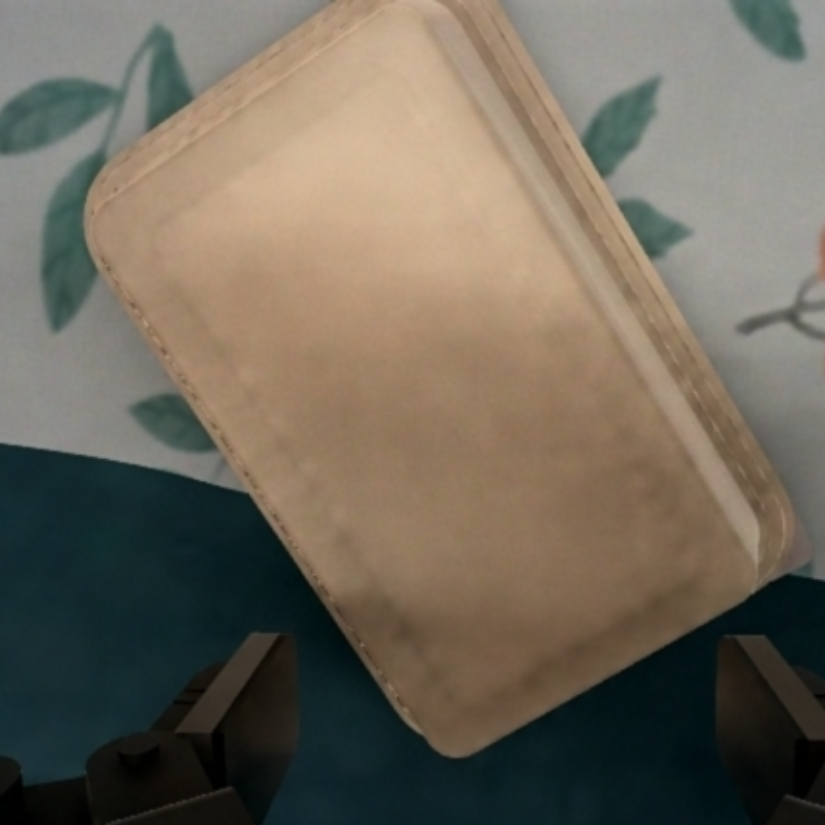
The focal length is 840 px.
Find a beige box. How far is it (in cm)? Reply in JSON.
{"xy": [403, 198], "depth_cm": 16.6}
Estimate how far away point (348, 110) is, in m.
0.164
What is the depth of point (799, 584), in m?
0.228
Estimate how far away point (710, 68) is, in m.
0.208
